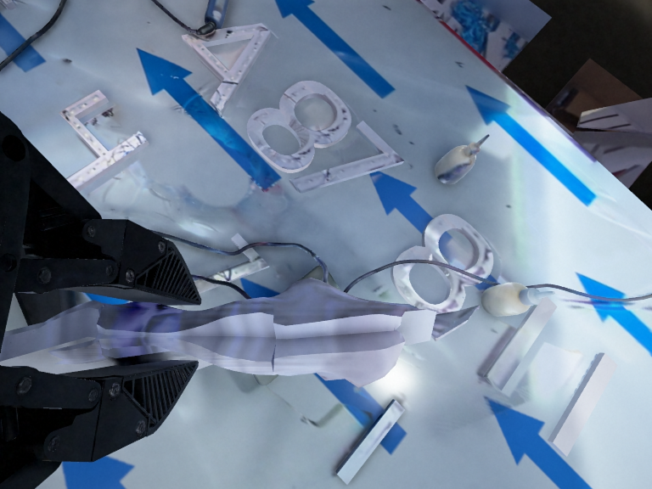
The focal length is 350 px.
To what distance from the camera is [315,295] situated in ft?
0.550

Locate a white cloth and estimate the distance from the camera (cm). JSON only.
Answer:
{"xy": [338, 327], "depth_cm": 15.4}

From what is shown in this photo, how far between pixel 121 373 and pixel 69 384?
3.2 cm

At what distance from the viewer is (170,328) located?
0.151 meters

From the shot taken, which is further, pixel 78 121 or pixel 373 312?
pixel 78 121

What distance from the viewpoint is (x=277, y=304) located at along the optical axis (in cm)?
15.8

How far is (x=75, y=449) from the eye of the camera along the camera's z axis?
100 millimetres

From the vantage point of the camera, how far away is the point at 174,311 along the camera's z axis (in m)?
0.163

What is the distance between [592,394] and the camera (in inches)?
18.14

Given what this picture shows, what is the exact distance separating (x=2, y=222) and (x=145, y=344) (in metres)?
0.097

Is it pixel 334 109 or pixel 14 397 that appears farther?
pixel 334 109

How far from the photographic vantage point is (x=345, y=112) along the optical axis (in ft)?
1.672

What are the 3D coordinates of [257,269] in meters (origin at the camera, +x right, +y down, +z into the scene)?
(-0.083, 0.031, 0.425)

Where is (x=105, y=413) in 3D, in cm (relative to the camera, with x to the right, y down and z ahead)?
(-7.1, 5.5, 11.2)

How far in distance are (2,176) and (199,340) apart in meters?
0.099

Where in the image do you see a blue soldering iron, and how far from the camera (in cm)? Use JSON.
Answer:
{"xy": [213, 21], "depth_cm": 49.8}

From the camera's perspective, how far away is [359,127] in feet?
1.664

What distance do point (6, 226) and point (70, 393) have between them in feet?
0.185

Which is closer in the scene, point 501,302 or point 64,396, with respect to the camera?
point 64,396
